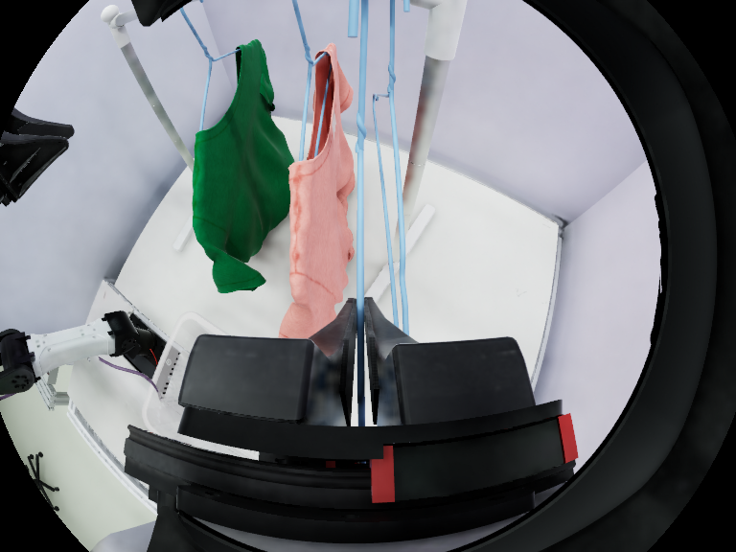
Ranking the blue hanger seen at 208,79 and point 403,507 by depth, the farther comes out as the blue hanger seen at 208,79.
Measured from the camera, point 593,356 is 40 cm away.
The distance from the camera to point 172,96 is 50 cm.
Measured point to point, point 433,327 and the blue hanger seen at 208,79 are 57 cm apart.
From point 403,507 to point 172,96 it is 91 cm.
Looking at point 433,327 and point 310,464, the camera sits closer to point 310,464.
